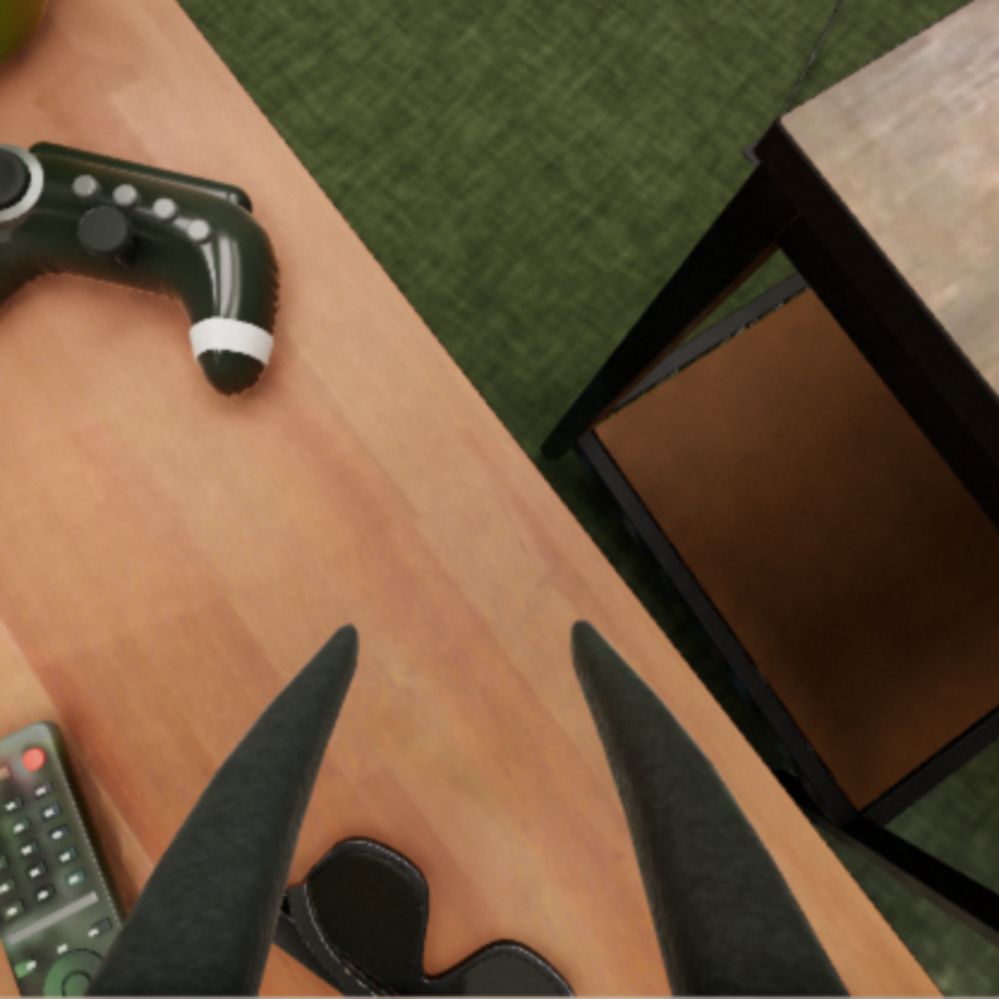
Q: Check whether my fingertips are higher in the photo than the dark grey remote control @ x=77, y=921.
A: Yes.
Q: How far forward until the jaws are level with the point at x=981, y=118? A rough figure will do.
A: To be level with the point at x=981, y=118, the gripper must still advance 7 centimetres.
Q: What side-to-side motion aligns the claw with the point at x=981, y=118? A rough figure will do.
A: The side-to-side move that centers the gripper on the point at x=981, y=118 is 18 centimetres to the right.
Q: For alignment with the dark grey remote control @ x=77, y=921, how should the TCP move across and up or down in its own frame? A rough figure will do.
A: The sideways and vertical offset from the gripper's axis to the dark grey remote control @ x=77, y=921 is 15 centimetres to the left and 13 centimetres down.
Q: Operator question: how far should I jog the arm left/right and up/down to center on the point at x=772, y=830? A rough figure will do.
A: In the wrist camera view, aligning the jaws with the point at x=772, y=830 takes a move of 13 centimetres to the right and 12 centimetres down.
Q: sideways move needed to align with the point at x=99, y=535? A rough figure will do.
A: The TCP must translate sideways to align with the point at x=99, y=535, by 16 centimetres to the left.
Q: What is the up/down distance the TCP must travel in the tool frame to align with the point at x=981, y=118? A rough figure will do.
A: Looking through the wrist camera, the vertical separation between the gripper's forward line and the point at x=981, y=118 is 16 centimetres up.
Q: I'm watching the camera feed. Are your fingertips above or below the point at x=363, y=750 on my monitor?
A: In the image, the fingertips are above the point at x=363, y=750.
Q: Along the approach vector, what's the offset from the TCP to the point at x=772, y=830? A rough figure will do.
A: Along the gripper's pointing direction, the point at x=772, y=830 lies ahead of the fingertips by 5 centimetres.
